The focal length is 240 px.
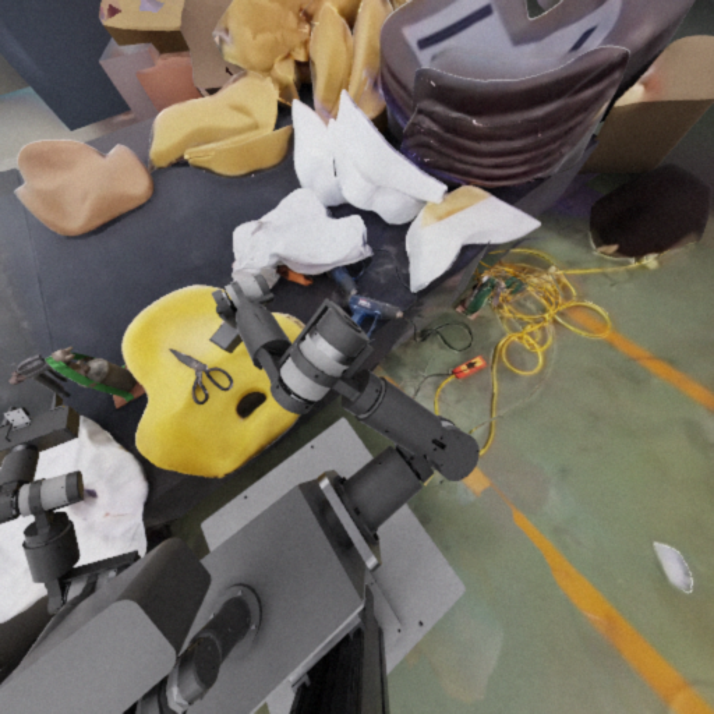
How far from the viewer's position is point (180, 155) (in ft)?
4.731

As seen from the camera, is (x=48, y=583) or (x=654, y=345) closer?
(x=48, y=583)

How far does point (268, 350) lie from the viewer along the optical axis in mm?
361

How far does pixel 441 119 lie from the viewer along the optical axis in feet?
3.074

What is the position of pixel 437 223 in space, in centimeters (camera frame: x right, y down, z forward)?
(34.5, -57.3, 103.0)

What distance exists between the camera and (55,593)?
51.6 centimetres

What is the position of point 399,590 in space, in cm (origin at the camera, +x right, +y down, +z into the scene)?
(11.5, 63.0, 64.5)

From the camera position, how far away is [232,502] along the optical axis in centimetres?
75.0

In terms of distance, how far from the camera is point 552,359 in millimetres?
1218

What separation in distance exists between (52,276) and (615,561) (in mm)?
2695

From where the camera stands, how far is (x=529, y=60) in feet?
3.659

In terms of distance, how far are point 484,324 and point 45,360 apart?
5.646 ft

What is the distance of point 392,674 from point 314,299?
1.359 meters

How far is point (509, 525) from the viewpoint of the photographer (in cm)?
94.8

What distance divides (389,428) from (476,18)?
1942 mm

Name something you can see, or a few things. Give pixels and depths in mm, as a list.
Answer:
- tan cushion [67,172]: 1275 mm
- yellow coiled cord [551,313]: 1298 mm
- white foam sheet [458,212]: 1049 mm
- white crumpled cover [289,236]: 1039 mm
- mustard cushion [241,103]: 1593 mm

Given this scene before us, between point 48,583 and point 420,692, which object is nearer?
point 48,583

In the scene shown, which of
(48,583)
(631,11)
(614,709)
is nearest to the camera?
(48,583)
